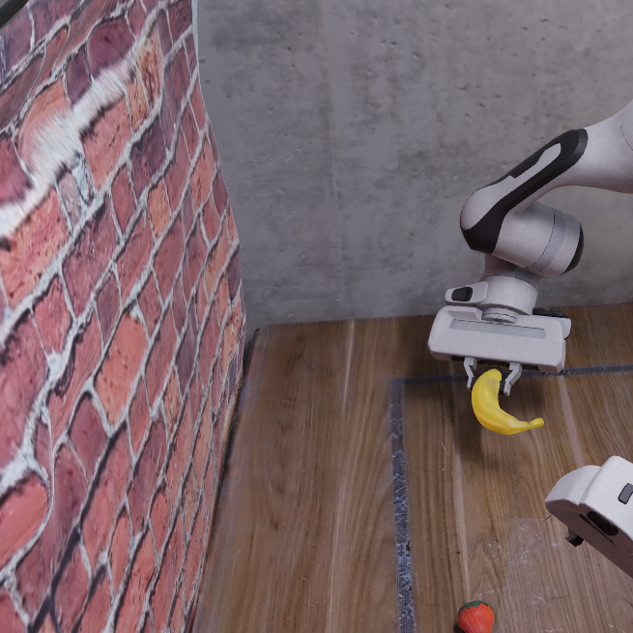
Q: From where the camera sits, does the spot at pixel (436, 306) lie nearer than the yellow banana near (502, 418)?
A: nope
Q: How far is the spot at pixel (280, 67) from me, looking through this camera (m)?
A: 2.07 metres
Q: I want to know how far the spot at pixel (429, 239) is from the camera. (in m)
A: 2.19 metres
Q: depth check: the spot at pixel (609, 166) beyond the spot at pixel (585, 419)?
A: nope
Q: Estimate depth: the spot at pixel (260, 510). (in m)
A: 1.78 metres
Q: please estimate depth for the spot at pixel (14, 401)
(in m)
A: 1.06 metres
